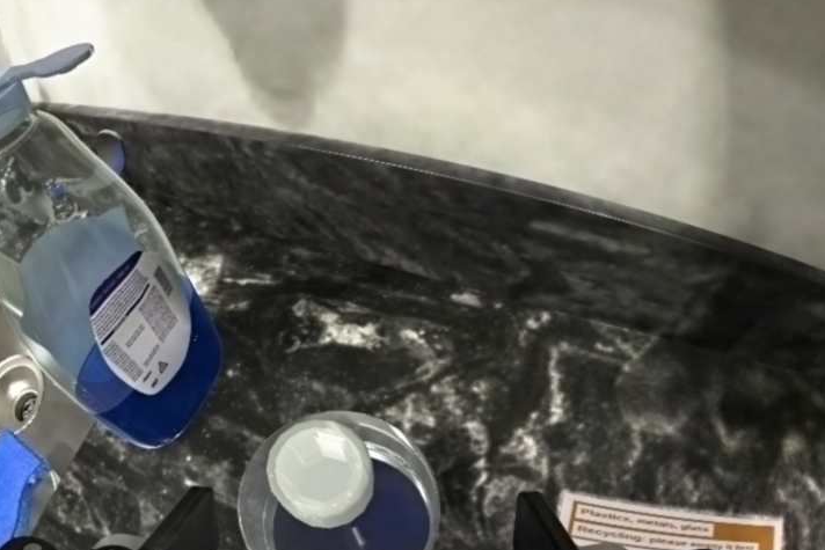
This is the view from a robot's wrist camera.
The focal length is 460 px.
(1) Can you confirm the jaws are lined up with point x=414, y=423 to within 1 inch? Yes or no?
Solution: no
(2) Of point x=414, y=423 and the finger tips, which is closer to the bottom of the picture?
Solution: the finger tips
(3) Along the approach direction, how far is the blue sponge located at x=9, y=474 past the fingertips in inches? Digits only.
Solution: 6.5
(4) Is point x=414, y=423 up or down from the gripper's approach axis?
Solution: down
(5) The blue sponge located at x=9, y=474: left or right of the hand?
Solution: left
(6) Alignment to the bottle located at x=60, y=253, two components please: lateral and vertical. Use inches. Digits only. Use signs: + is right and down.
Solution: -4.9, -3.0
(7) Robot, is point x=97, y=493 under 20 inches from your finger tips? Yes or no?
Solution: yes
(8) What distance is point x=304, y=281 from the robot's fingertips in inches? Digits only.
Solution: 9.4
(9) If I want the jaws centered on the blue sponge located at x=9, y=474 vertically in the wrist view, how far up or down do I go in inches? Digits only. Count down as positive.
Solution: 5.0
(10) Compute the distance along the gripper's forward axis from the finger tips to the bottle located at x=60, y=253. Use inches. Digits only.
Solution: 1.1
